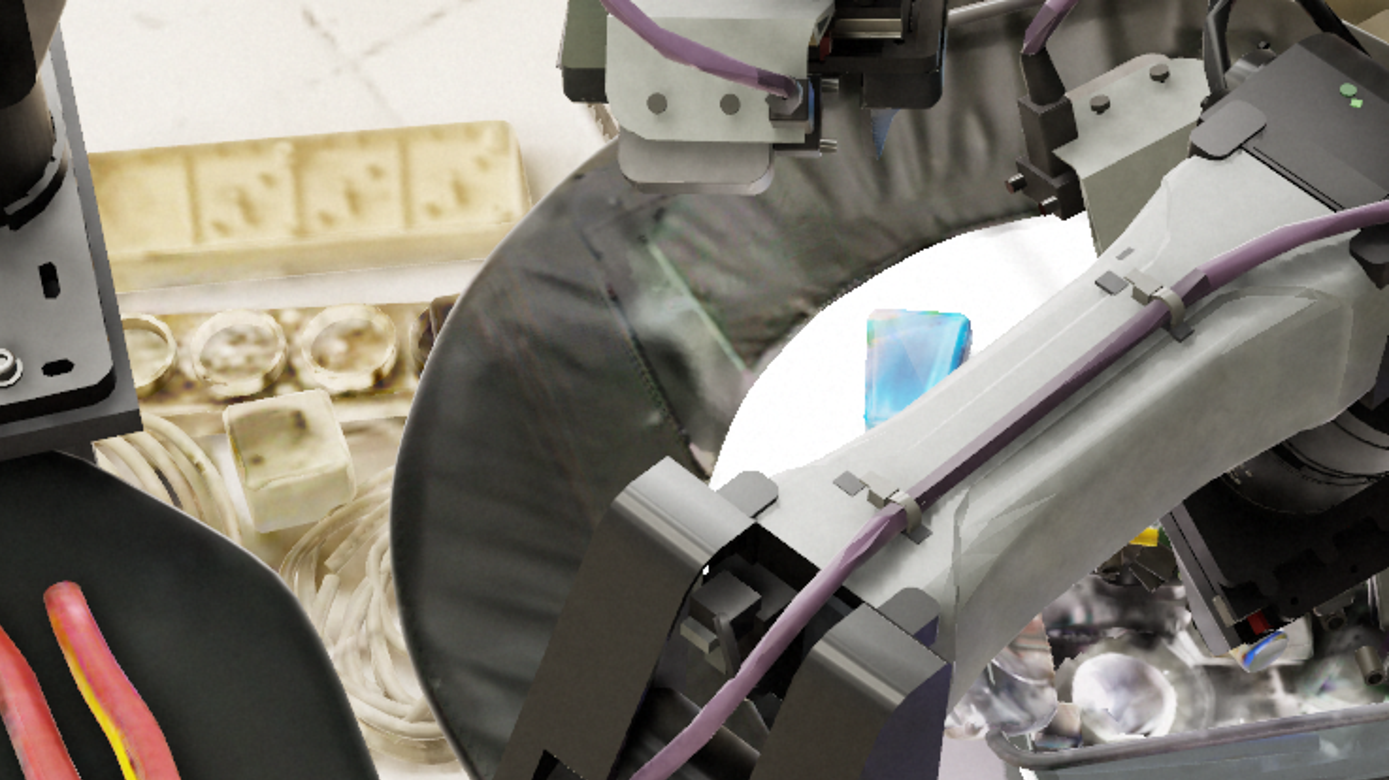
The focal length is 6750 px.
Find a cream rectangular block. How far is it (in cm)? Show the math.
Position in the image: (266, 196)
Edge pixels: (305, 135), (318, 274)
Apparent span = sqrt((318 - 305)^2 + (274 - 135)^2) = 140 px
Physical span: about 5.7 cm
Depth = focal length * physical span / apparent span = 6750 * 5.7 / 140 = 274.8 cm
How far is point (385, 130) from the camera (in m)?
2.675
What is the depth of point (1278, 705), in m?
1.999
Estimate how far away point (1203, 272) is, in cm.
164.4
